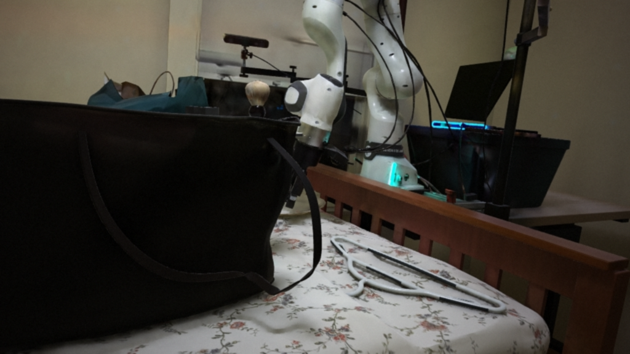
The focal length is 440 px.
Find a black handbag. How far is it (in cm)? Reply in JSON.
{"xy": [126, 185], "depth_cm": 54.4}
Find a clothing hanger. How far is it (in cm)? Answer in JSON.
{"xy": [434, 276], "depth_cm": 85.9}
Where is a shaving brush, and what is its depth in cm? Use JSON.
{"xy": [259, 96], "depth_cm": 95.3}
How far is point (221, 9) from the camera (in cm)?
194.8
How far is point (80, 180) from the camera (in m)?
0.525
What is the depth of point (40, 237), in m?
0.516
